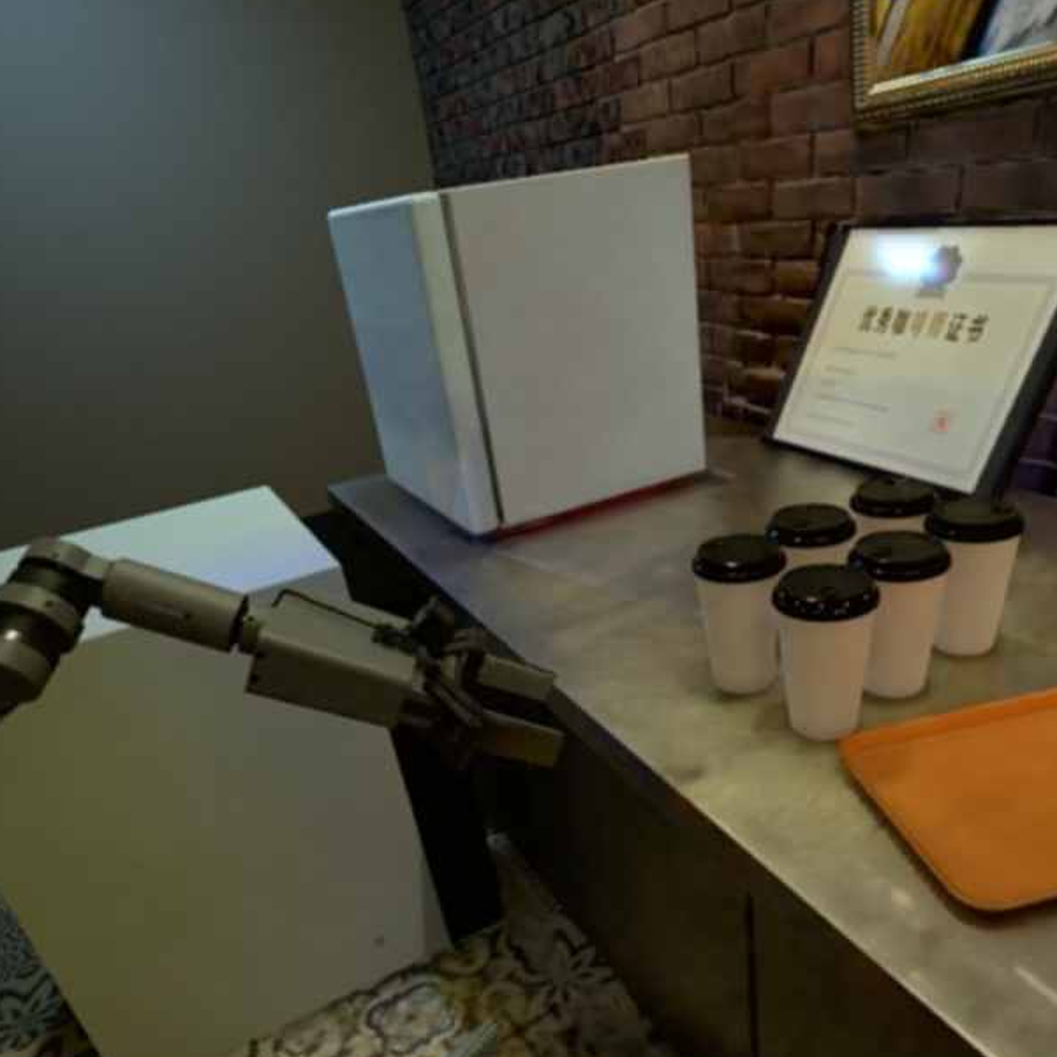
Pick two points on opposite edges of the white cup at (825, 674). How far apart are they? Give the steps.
Actual size ≈ 6.9 cm
Edges: (784, 674), (864, 674)
Apparent size = 864 − 784 = 80 px
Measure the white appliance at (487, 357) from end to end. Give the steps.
Actual size ≈ 58.4 cm
Edges: (364, 376), (697, 327)
Apparent size = √((697 − 364)² + (376 − 327)²) = 337 px
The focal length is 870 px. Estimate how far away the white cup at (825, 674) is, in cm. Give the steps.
Depth = focal length × actual size ÷ apparent size = 870 × 6.9 ÷ 80 = 75.0 cm
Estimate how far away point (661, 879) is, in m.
1.13
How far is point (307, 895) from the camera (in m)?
1.48
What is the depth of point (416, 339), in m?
1.27
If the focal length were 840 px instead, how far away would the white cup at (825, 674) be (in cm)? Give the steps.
Depth = focal length × actual size ÷ apparent size = 840 × 6.9 ÷ 80 = 72.5 cm
